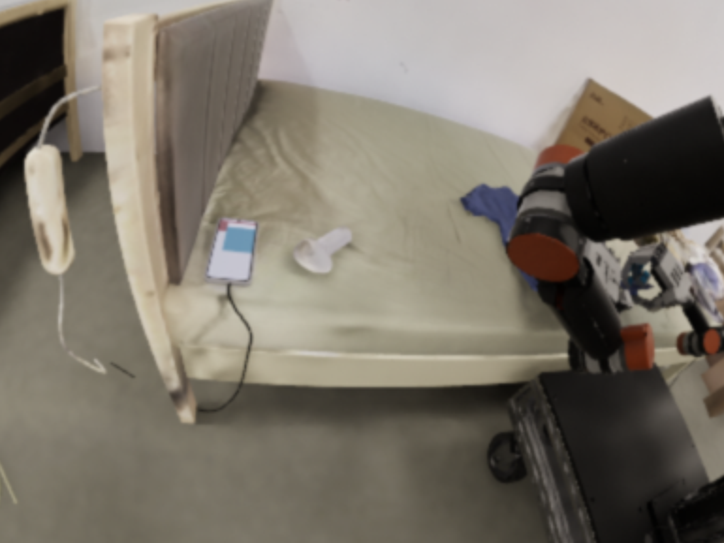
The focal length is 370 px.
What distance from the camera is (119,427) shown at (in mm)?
665

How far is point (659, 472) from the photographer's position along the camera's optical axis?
52.2 cm

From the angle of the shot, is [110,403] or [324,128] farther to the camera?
[324,128]

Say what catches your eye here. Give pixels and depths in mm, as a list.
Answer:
- white handheld gadget (313, 256): 566 mm
- smartphone (224, 267): 528 mm
- grey padded headboard (126, 55): 234 mm

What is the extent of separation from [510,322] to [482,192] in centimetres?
46.9

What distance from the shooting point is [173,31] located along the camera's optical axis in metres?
0.276

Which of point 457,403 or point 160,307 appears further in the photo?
point 457,403

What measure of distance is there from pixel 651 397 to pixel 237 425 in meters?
1.037

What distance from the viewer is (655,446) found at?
574 millimetres

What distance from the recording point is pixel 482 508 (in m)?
0.755

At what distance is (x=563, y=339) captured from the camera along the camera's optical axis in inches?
27.14

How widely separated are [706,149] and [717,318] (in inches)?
60.54

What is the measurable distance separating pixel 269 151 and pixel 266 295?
1.509 feet

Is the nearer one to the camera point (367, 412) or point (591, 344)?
point (591, 344)

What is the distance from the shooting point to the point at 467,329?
0.605 m

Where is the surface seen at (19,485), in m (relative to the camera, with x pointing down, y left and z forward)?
(0.469, 0.783, 0.459)

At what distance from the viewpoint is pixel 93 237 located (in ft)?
3.374

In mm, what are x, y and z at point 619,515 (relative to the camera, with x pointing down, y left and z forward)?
(445, -468, 441)
